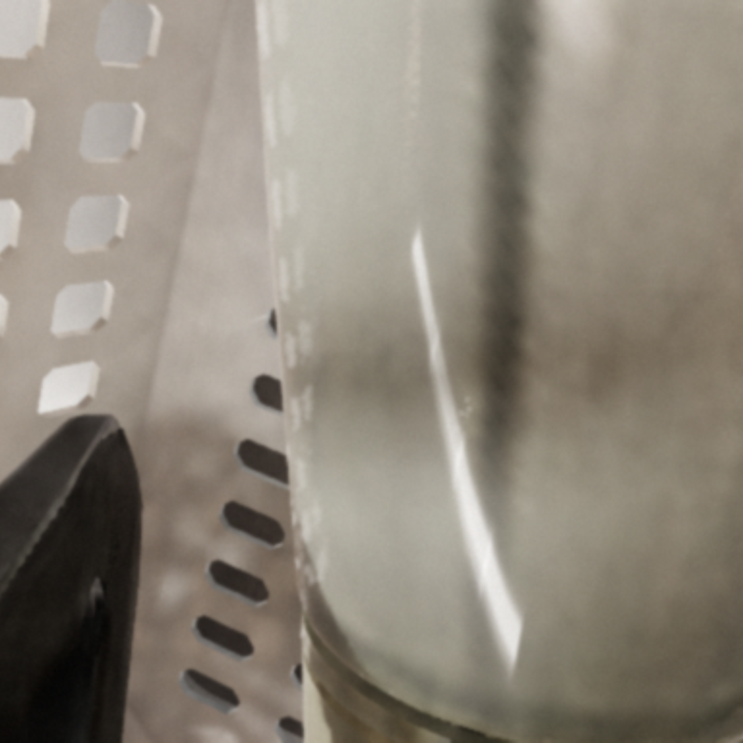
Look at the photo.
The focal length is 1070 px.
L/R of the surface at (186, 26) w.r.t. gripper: left
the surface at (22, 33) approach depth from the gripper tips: 6.9 centimetres
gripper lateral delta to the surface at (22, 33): 6.1 centimetres left
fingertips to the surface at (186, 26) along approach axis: 4.5 centimetres
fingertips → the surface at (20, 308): 5.6 centimetres
